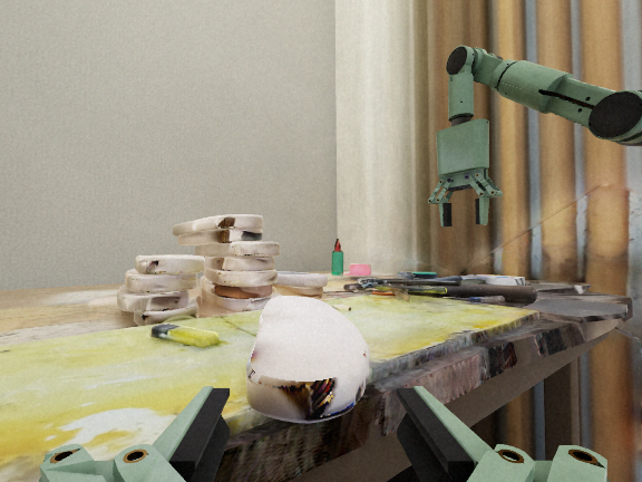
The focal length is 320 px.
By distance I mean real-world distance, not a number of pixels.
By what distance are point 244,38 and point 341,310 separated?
1260mm

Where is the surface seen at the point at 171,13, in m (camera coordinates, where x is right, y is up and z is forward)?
(-0.529, 0.795, 1.088)

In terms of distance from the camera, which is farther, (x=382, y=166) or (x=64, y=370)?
(x=382, y=166)

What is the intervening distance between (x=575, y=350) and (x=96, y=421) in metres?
0.684

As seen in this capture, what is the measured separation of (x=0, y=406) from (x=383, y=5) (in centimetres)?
166.2

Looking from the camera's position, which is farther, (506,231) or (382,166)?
(382,166)

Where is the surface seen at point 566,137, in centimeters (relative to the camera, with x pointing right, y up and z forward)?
(64.1, 27.2, 89.8)

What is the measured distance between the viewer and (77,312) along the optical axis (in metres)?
0.493

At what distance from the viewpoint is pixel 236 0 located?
1251mm

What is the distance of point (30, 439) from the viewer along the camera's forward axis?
145 mm

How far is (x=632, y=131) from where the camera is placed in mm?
469

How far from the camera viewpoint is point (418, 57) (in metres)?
1.232

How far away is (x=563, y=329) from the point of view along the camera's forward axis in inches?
17.25

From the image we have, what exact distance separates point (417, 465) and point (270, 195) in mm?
1265

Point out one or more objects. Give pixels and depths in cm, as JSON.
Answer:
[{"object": "yellow oblong block", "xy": [180, 333], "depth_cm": 29.8}]

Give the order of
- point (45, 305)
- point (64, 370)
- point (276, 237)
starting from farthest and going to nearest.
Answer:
point (276, 237), point (45, 305), point (64, 370)

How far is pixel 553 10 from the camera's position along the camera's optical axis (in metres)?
0.920

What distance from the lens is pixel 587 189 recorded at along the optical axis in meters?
0.865
